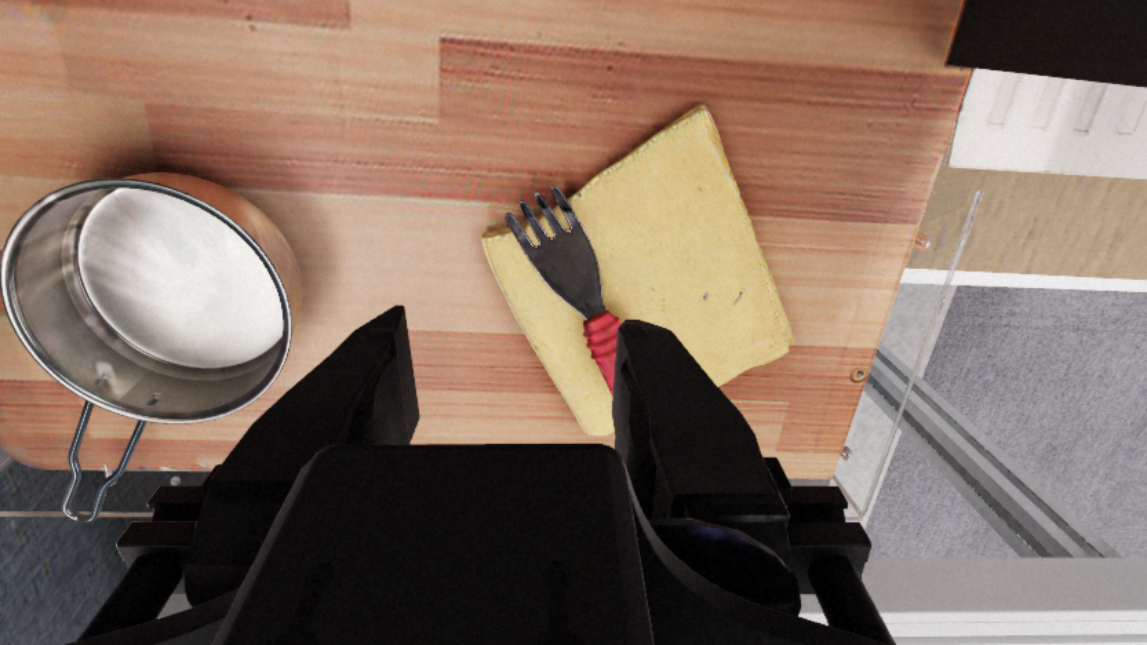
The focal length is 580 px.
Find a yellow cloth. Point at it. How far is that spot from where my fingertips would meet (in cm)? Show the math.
Where the fingertips would meet: pixel (512, 374), depth ≈ 12.2 cm
Yellow cloth: pixel (659, 193), depth ≈ 22.9 cm
Forward = object depth - fingertip depth = 22.9 - 12.2 = 10.7 cm
Right of the fingertips ≈ 5.1 cm
Down from the fingertips ≈ -4.9 cm
Distance = sqrt(forward^2 + right^2 + down^2) = sqrt(10.7^2 + 5.1^2 + (-4.9)^2) = 12.8 cm
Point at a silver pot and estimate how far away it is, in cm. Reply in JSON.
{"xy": [112, 323], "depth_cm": 24.4}
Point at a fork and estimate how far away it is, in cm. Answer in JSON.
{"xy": [574, 285], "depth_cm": 24.0}
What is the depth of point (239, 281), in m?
0.240
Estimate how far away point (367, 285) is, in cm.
24.5
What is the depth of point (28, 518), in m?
0.367
